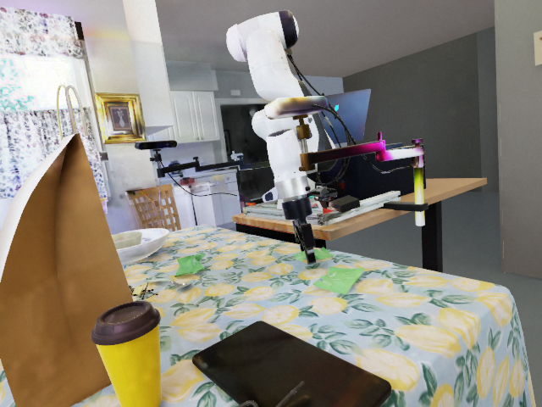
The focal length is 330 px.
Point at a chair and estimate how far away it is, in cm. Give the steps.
Location: (153, 197)
Edges: (134, 213), (176, 206)
Apparent size = √((176 - 134)² + (213 - 206)²) = 43 px
Actual size ≈ 27.3 cm
Depth = focal length · actual size / apparent size = 330 · 27.3 / 43 = 209.5 cm
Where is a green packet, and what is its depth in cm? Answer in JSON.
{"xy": [338, 281], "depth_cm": 72.1}
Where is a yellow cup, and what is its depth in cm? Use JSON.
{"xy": [137, 380], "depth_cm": 40.5}
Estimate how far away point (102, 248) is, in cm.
48.6
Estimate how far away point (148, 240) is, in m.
1.343
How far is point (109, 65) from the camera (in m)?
2.002
